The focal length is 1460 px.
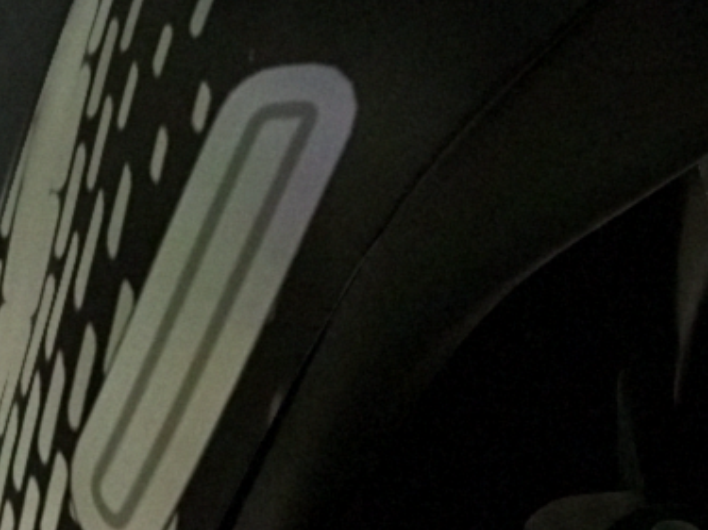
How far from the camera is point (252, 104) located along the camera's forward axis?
119mm

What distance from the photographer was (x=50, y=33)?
14.8 centimetres

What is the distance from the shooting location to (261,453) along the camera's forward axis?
120 millimetres

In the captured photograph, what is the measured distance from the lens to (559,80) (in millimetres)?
102

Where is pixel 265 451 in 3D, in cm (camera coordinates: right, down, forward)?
(-0.7, 1.5, 12.0)

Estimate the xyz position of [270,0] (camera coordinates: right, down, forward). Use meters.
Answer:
(-0.007, -0.022, 0.121)

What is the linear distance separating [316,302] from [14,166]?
0.05 meters

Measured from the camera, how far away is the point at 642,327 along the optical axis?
0.18m

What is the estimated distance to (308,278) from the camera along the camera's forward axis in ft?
0.37

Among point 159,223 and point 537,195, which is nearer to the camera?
point 537,195

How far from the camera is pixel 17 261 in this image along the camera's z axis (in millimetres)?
149

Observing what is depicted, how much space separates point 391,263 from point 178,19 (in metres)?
0.03

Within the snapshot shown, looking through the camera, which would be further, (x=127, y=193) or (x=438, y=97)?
(x=127, y=193)

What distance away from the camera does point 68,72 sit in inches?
5.67

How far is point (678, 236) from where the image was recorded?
0.536 feet

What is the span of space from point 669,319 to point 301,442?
67 mm

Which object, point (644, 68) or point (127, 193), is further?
point (127, 193)

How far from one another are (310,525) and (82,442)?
2.6cm

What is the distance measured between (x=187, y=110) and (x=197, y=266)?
14 millimetres

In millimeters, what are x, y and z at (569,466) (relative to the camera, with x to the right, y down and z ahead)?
(28, 26, 187)
